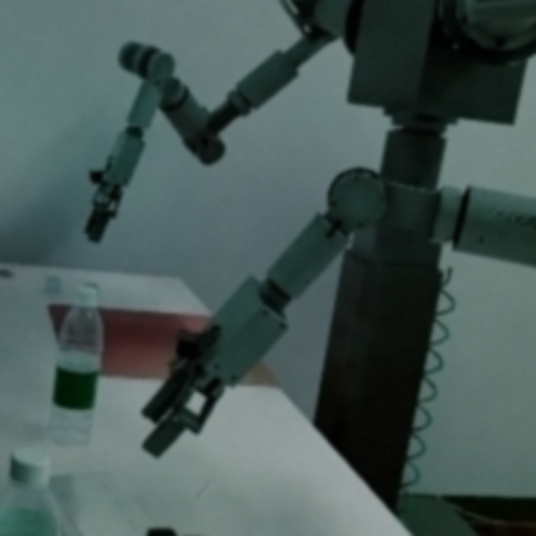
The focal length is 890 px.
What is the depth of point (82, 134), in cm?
236.6
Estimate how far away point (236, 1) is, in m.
2.377
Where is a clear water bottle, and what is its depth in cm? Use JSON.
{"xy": [65, 425], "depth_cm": 122.3}
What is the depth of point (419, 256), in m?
1.503
